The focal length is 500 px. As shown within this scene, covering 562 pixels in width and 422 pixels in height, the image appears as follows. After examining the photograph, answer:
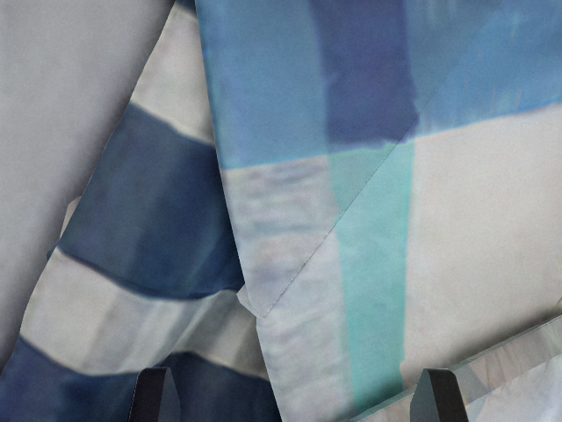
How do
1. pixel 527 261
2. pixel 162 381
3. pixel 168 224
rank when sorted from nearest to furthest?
1. pixel 162 381
2. pixel 168 224
3. pixel 527 261

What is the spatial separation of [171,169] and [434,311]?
0.100 metres

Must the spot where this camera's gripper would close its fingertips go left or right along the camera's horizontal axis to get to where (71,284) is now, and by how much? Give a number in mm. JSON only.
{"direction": "left", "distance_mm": 56}

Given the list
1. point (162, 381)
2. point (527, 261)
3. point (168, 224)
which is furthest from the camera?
point (527, 261)

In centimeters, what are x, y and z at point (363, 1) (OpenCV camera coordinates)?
(1.9, -4.9, 11.8)

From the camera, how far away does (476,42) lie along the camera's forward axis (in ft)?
0.413

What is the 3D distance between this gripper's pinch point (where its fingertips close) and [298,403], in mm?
40

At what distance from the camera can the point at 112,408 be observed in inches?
5.74

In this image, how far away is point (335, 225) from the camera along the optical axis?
13.0 centimetres

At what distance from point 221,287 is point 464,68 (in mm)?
89

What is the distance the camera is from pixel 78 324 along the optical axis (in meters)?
0.128

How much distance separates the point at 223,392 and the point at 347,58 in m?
0.112

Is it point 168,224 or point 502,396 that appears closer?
point 168,224

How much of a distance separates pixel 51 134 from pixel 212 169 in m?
0.046

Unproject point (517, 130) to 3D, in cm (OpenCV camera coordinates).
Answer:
(6.8, -2.3, 14.4)

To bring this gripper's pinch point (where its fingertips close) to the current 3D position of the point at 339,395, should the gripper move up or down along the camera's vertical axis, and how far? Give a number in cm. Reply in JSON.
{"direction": "down", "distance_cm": 2.1}

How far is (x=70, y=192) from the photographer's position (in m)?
0.138

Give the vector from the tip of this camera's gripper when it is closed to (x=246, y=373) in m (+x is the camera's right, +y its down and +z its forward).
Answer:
(-0.015, 0.016, 0.048)

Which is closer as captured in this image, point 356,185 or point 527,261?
point 356,185

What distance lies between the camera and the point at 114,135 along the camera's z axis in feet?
0.393

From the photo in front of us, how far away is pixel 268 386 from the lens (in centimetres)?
17.1

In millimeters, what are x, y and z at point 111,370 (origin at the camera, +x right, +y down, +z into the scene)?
(-45, 43, 134)

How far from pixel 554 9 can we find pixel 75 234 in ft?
0.446

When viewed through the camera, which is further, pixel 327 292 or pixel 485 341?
pixel 485 341

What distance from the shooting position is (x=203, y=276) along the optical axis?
0.448 ft

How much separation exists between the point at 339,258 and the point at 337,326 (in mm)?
24

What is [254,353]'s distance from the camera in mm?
167
